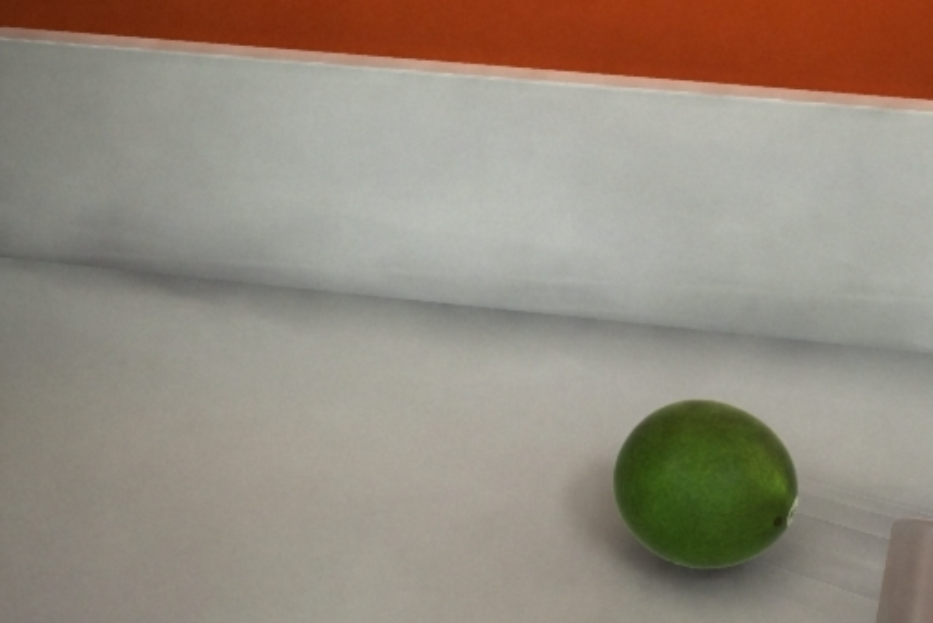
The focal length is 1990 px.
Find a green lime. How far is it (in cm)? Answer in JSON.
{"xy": [711, 461], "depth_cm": 64.8}
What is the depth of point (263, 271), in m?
0.865
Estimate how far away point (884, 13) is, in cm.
76.2
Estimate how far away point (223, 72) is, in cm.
82.2
